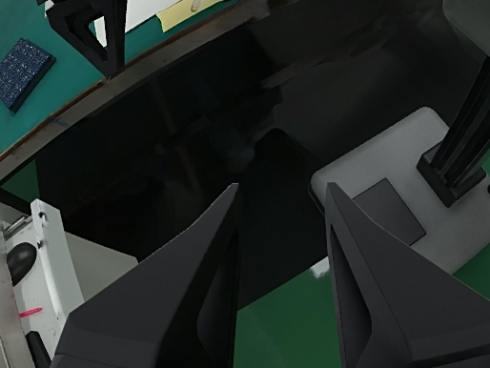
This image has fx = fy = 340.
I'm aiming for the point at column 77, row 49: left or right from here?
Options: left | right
left
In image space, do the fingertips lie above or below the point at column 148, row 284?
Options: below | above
above
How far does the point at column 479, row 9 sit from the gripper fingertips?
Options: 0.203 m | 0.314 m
0.314 m
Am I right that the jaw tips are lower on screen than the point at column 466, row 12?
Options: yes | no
yes
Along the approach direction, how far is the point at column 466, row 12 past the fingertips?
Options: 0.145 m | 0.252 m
0.252 m
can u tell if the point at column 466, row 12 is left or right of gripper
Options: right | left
right
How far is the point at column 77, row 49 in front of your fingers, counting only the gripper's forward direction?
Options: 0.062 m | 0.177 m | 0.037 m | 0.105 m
0.177 m
